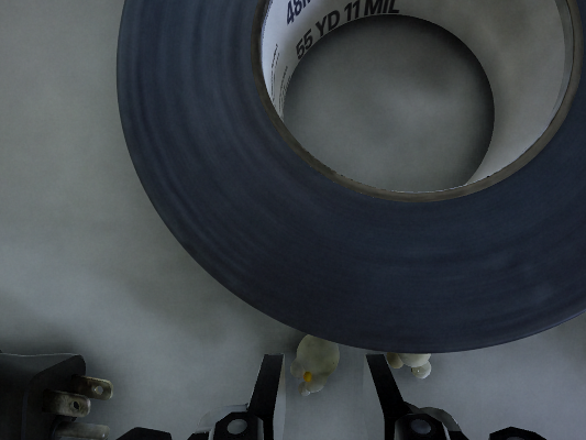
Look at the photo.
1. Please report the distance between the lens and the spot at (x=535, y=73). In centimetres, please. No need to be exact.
12 centimetres
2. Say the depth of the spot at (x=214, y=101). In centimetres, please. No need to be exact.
10 centimetres
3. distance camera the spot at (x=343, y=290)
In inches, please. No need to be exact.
4 inches
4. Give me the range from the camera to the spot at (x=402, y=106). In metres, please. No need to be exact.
0.15 metres
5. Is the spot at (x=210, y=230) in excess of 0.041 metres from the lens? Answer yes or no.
Yes
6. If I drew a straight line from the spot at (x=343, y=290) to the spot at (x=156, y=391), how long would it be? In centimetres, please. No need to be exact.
10 centimetres
